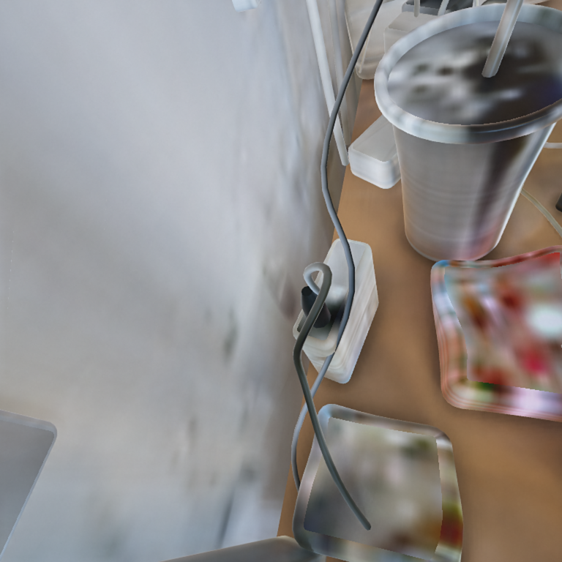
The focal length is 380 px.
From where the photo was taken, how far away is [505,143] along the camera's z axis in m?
0.159

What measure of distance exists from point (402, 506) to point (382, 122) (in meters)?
0.262

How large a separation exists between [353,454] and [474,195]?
0.142 metres

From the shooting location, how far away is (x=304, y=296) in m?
0.162

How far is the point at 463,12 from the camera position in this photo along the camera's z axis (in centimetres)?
18.7

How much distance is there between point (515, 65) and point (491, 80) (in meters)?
0.013

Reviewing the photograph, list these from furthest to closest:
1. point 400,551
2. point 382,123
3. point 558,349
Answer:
point 382,123, point 558,349, point 400,551

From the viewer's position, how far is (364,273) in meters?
0.196

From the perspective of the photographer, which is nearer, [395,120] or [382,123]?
[395,120]

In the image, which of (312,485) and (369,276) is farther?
(369,276)

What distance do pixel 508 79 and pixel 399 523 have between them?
0.650 ft

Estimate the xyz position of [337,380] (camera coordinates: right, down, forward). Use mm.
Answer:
(34, 60, 229)

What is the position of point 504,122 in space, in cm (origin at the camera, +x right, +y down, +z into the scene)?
(8.6, -6.1, 14.6)

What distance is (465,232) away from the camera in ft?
0.718

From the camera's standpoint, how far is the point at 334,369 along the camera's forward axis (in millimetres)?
207

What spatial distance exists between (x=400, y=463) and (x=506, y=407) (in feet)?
0.197

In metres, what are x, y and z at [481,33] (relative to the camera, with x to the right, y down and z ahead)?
(0.097, -0.119, 0.183)

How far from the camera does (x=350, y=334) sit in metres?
0.203

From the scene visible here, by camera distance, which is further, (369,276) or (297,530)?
(369,276)

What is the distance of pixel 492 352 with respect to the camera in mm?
195

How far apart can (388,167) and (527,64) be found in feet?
0.388

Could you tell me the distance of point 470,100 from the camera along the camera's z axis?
163 millimetres

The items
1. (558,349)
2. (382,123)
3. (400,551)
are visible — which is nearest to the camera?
(400,551)
